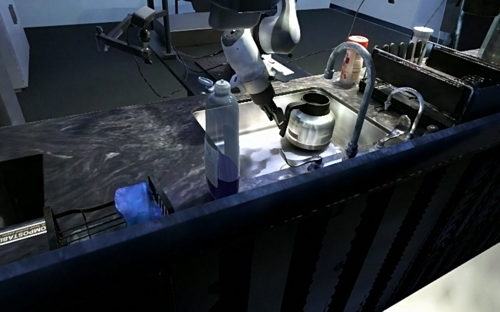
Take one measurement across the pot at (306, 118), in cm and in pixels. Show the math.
Physical size: about 20.4 cm
Opposite edges: (302, 148), (316, 93)
Size in the image = sqrt((316 - 302)^2 + (148 - 93)^2) = 57 px
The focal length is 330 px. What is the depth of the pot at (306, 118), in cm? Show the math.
Depth = focal length * physical size / size in the image = 330 * 20.4 / 57 = 118.1 cm
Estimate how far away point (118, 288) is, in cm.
54.9
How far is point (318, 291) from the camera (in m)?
0.99
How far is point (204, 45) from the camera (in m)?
1.88
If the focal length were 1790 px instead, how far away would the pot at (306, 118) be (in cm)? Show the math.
Depth = focal length * physical size / size in the image = 1790 * 20.4 / 57 = 640.6 cm
